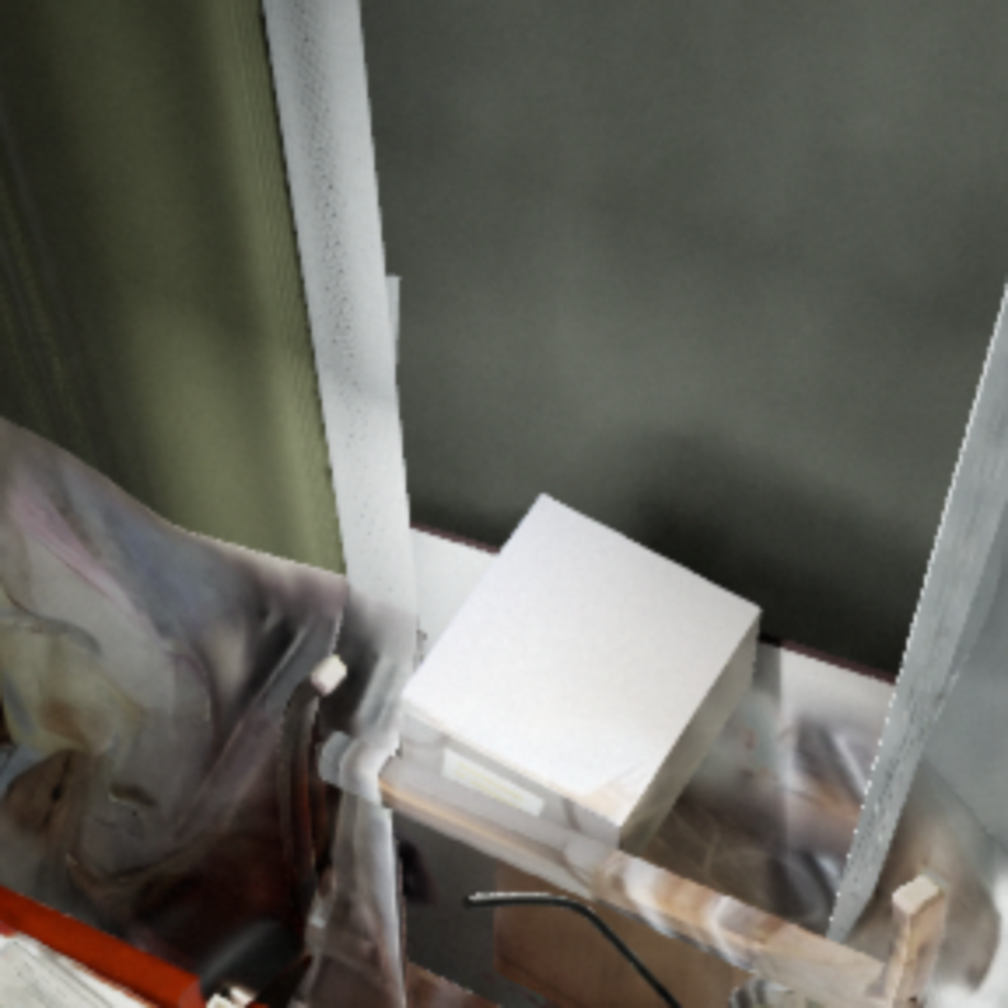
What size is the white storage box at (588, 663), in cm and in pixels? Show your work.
Physical size ≈ 18.6 cm
Edge pixels: (514, 805), (649, 549)
Size in pixels = √((649 − 514)² + (805 − 549)²) = 289 px
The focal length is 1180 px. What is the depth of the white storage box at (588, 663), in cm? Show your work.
Distance = focal length × physical size / size in pixels = 1180 × 18.6 / 289 = 75.9 cm
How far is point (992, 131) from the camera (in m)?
1.04
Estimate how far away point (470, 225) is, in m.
1.37
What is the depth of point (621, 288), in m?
1.32
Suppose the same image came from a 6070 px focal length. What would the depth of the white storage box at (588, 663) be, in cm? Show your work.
Distance = focal length × physical size / size in pixels = 6070 × 18.6 / 289 = 390.7 cm
